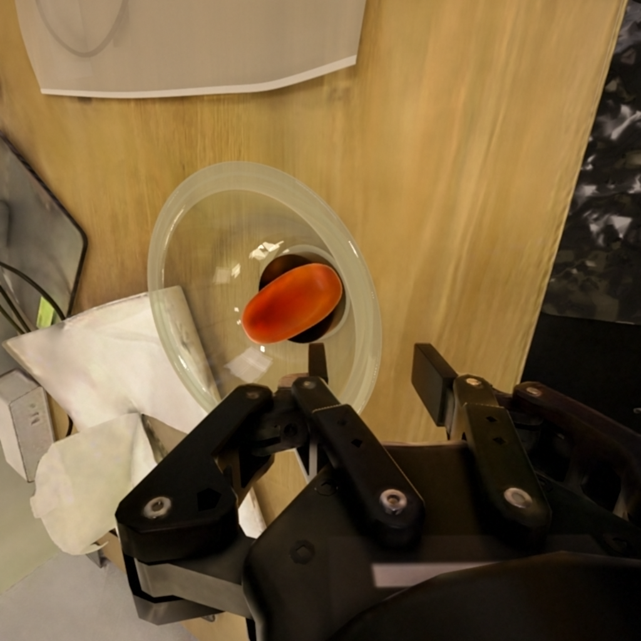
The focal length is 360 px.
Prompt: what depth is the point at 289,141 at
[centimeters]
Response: approx. 25.2 cm

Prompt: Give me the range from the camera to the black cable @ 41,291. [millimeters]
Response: approx. 433 mm

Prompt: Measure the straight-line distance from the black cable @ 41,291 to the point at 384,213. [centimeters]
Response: approx. 43.0 cm

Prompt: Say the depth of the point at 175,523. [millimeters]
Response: approx. 70 mm

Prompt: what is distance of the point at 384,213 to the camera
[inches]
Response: approx. 9.1 in

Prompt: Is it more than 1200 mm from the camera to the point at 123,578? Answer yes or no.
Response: no

